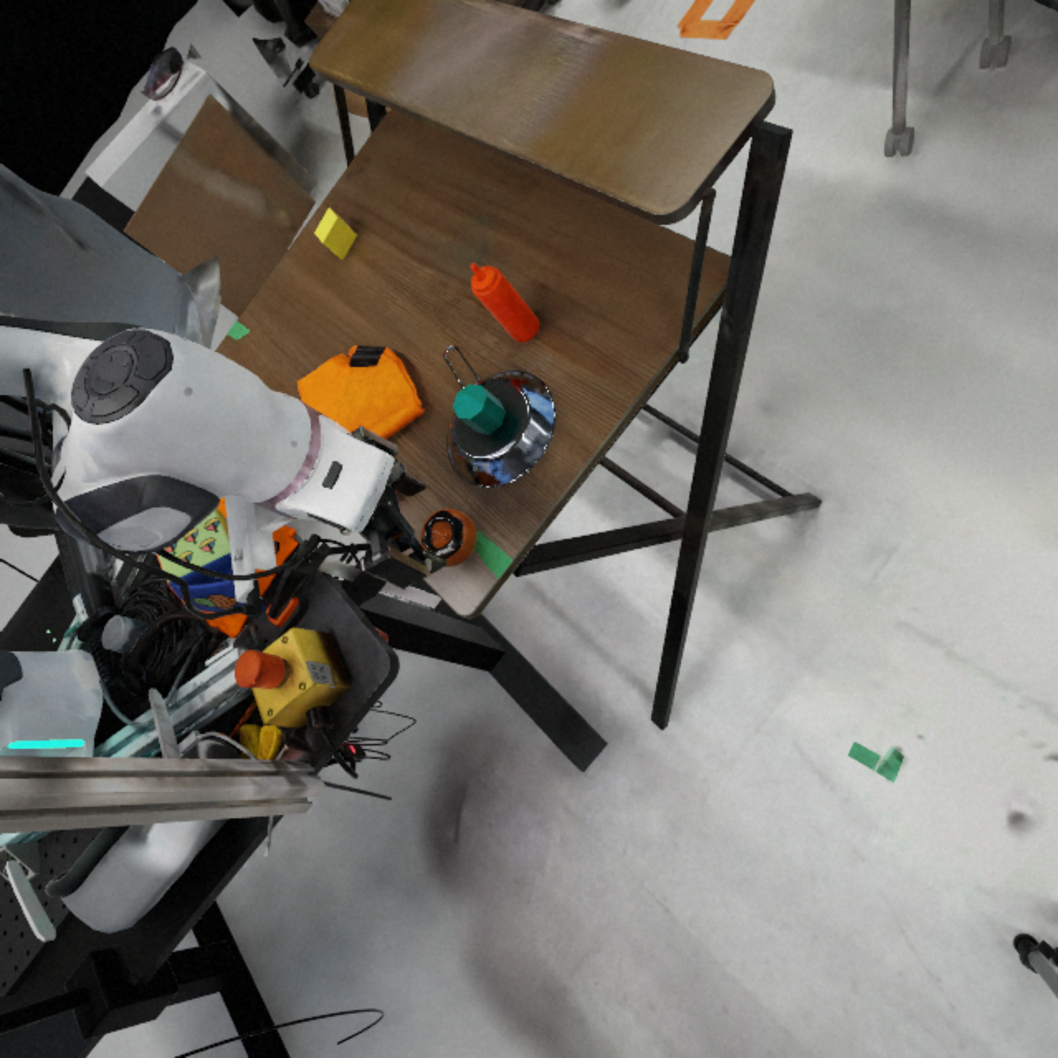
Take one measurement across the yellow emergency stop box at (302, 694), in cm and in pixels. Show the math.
Physical span: about 10.3 cm
Edges: (275, 641), (320, 728)
Span in the image = sqrt((320 - 275)^2 + (728 - 641)^2) = 98 px
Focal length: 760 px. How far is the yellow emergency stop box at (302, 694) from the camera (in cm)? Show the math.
Depth = focal length * physical span / span in the image = 760 * 10.3 / 98 = 79.9 cm
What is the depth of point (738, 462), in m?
1.36
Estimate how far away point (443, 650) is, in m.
1.33
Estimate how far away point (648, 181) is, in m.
0.65
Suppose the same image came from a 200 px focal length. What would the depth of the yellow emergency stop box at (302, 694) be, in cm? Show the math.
Depth = focal length * physical span / span in the image = 200 * 10.3 / 98 = 21.0 cm
